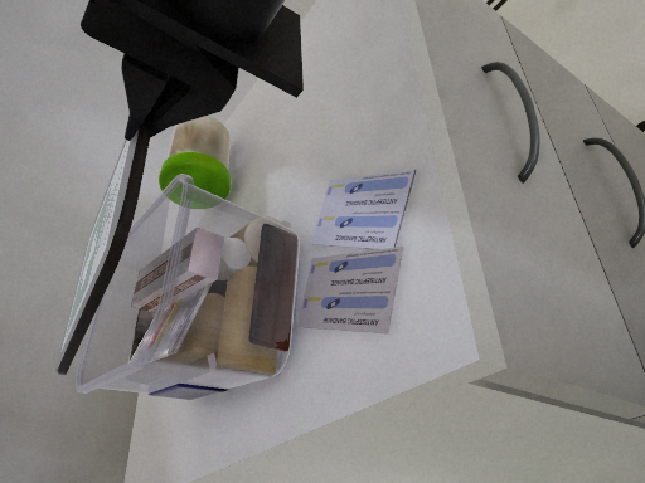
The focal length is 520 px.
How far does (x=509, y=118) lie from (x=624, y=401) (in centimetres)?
20.8

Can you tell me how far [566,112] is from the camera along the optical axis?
0.49 m

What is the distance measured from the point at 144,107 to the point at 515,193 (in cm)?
22.3

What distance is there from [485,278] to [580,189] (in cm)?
20.2

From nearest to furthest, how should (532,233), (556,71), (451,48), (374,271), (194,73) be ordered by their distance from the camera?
(194,73) → (374,271) → (532,233) → (451,48) → (556,71)

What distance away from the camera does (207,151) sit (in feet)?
1.68

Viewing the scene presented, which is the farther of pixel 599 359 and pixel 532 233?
pixel 532 233

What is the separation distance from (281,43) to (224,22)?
1.67 inches

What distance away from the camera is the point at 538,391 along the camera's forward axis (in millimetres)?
261

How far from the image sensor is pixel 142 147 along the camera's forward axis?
0.27m

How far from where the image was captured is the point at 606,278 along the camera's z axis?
1.142 ft

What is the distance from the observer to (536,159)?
0.34 m

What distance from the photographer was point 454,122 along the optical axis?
32.4 cm

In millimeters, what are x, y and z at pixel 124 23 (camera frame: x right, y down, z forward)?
(-84, -93, 222)

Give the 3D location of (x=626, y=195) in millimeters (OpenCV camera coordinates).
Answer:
(276, -42, 476)

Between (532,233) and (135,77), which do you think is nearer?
(135,77)

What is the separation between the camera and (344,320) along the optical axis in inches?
11.82
